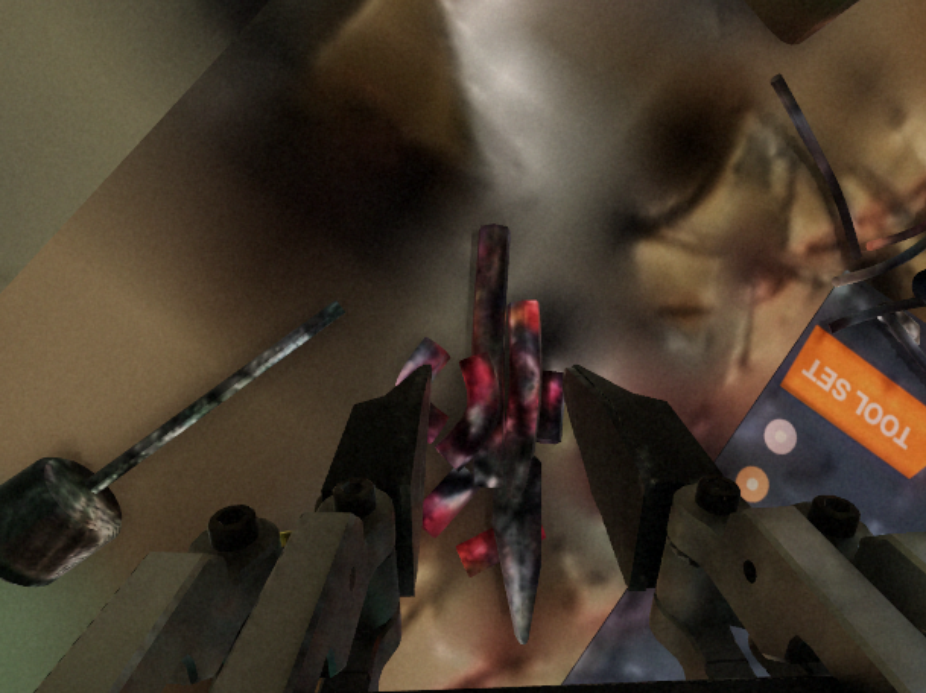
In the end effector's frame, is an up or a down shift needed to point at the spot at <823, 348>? Down.
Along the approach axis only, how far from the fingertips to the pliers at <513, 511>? 4.4cm.
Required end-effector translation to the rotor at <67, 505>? Left by 13.9cm, down by 5.6cm and forward by 3.0cm.
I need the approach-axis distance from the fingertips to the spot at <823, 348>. 9.8cm.
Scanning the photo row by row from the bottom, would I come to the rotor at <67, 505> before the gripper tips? Yes.
